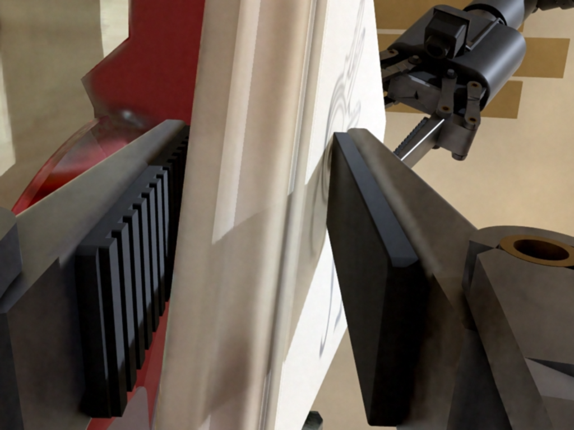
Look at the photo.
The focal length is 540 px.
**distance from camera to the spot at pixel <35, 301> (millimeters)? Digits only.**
43

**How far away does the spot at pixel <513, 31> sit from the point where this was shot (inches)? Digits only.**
17.1

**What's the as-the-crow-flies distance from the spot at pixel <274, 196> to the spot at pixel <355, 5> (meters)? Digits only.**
0.058

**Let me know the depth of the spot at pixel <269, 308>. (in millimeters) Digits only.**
85

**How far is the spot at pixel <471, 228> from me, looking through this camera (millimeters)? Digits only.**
58

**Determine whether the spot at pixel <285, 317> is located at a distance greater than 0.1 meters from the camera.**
no

